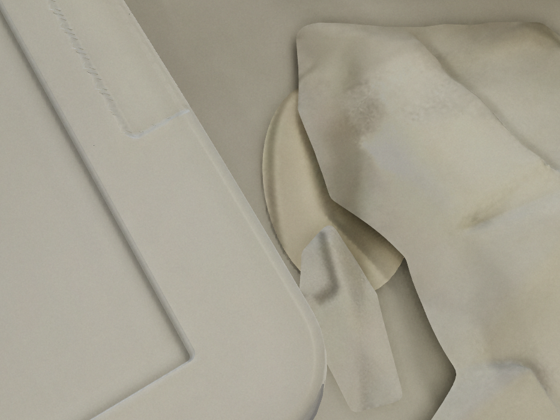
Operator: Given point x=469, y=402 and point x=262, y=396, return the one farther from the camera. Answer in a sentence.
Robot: It's point x=469, y=402.
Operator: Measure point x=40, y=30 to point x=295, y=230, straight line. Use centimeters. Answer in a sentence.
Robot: I get 13.0 cm.
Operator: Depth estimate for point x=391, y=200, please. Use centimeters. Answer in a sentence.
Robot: It's 26.7 cm away.
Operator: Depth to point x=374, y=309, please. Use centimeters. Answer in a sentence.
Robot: Its depth is about 26.8 cm.
